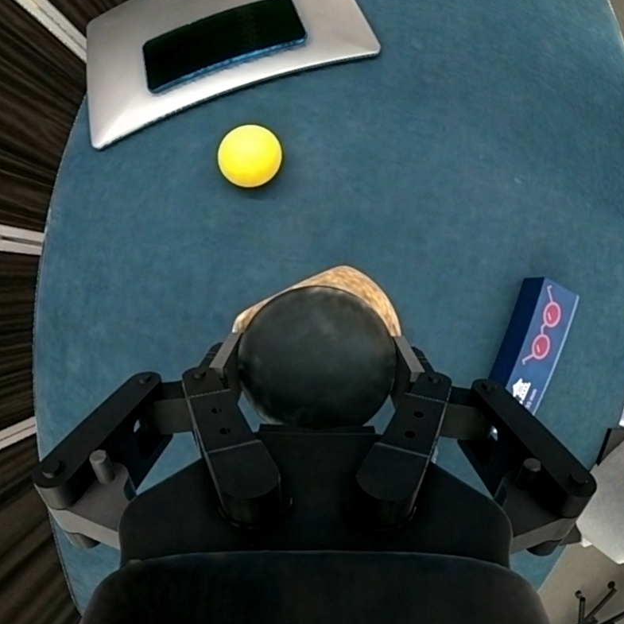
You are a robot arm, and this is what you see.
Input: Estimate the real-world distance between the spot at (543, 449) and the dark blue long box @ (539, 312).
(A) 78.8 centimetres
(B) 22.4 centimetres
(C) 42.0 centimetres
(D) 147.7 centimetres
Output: (B)
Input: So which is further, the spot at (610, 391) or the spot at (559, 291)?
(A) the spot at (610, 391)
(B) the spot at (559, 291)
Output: (A)
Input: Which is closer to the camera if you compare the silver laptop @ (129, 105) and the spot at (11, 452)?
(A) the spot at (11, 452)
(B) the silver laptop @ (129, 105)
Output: (B)
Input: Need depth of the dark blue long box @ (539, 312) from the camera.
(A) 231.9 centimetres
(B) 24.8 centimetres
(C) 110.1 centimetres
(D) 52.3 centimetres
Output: (B)
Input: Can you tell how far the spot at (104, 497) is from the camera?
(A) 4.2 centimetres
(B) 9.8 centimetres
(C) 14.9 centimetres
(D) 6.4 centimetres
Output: (D)
